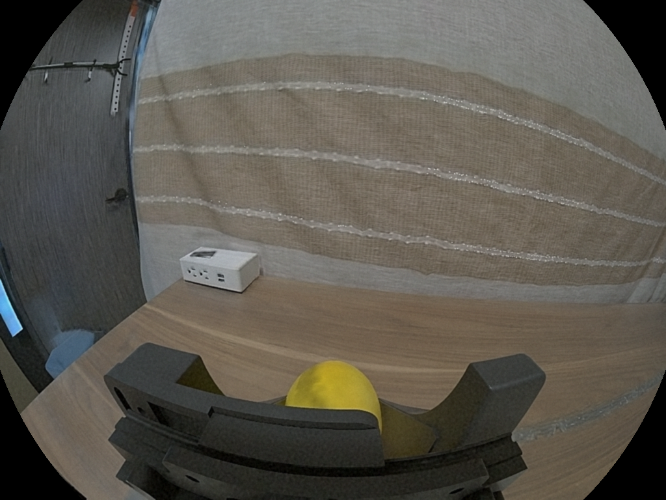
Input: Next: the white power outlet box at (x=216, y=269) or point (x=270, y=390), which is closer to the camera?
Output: point (x=270, y=390)
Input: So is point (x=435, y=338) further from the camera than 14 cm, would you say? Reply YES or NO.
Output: YES
